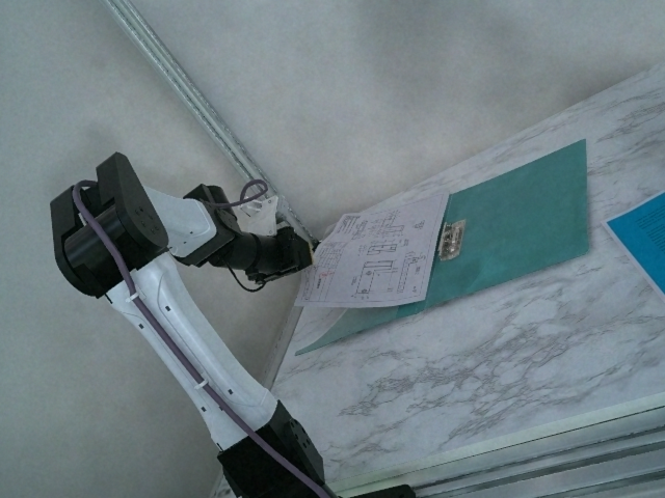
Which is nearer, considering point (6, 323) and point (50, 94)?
point (6, 323)

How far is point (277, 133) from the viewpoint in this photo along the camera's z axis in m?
1.39

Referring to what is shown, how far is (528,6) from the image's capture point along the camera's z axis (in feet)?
3.77

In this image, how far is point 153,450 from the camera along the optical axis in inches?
38.87

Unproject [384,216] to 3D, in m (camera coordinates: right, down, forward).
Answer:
(0.095, -0.059, 1.267)

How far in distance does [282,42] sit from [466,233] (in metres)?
0.50

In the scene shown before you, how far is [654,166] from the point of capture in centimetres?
93.0

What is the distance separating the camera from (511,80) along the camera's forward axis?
4.015ft

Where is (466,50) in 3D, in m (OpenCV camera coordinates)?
(0.231, -0.345, 1.211)

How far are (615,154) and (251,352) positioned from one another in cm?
68.0

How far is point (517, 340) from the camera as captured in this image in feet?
2.70

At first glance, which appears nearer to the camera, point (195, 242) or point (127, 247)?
point (127, 247)

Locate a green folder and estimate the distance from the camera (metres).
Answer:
(505, 216), 1.060 metres

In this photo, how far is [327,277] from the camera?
112.3 centimetres

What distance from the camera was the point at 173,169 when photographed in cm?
126.1

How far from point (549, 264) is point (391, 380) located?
25.3 cm

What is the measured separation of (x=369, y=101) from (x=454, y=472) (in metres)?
0.76

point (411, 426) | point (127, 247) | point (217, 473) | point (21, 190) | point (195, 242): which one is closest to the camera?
point (127, 247)

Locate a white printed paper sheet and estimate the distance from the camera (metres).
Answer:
(368, 271), 1.114 metres
